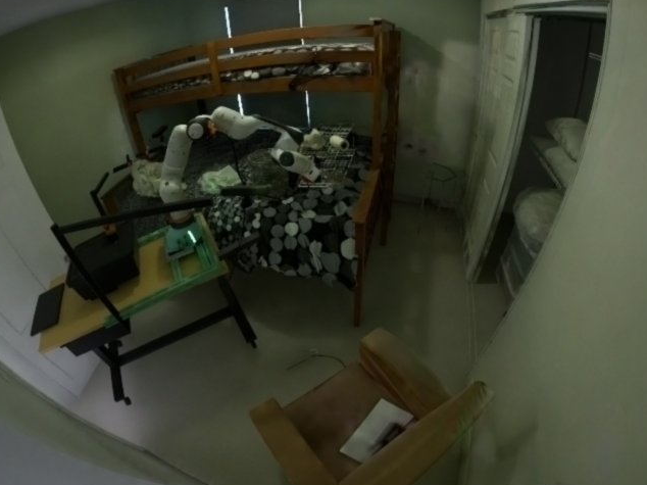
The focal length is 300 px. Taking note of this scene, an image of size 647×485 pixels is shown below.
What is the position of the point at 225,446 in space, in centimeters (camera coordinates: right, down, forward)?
(-58.9, 118.4, 137.4)

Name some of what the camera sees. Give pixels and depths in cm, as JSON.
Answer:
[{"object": "armchair", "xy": [387, 477], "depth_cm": 57.6}, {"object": "black flat slab", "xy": [41, 324], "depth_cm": 107.0}]

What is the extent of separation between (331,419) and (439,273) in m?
1.599

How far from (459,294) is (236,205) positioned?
1.776 m

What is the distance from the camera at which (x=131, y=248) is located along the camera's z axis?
4.002ft

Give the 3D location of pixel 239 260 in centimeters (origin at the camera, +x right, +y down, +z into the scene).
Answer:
(-52.8, 11.2, 180.0)

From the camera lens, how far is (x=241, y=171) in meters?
2.214

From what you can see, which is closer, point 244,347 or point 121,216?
point 121,216

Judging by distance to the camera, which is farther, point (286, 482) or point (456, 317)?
point (456, 317)

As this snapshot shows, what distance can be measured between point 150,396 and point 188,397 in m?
0.308

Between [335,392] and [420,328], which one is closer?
[335,392]

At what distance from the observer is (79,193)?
1.775m

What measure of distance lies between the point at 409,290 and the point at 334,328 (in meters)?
0.671

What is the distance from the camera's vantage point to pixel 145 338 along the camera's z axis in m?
1.963

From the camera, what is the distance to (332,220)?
164.9 cm

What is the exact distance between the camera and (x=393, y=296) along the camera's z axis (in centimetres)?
217.4

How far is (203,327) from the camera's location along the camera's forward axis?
1.840 m

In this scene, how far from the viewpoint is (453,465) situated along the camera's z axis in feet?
3.935
